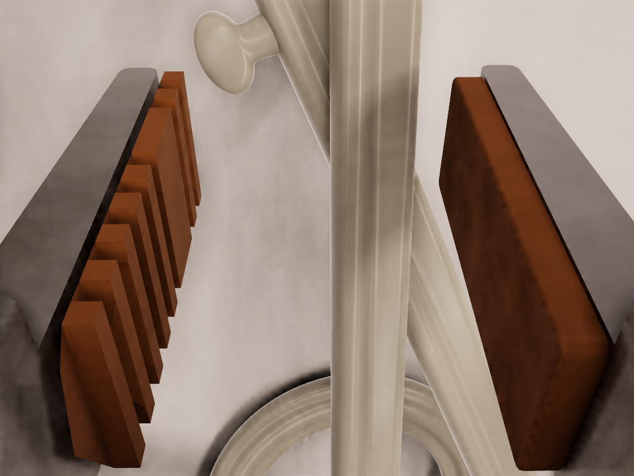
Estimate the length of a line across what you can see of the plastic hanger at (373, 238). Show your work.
Actual size ≈ 1.0 cm
Edge pixels: (330, 238), (411, 238)
Size in the image = 411 - 330 = 81 px
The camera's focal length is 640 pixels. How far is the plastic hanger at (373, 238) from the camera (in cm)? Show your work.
Depth = focal length · actual size / size in the image = 640 · 1.0 / 81 = 7.9 cm
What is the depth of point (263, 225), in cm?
12.0
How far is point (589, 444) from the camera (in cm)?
4.2
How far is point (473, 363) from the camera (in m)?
0.098
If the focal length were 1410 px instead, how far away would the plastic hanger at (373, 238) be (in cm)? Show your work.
Depth = focal length · actual size / size in the image = 1410 · 1.0 / 81 = 17.4 cm
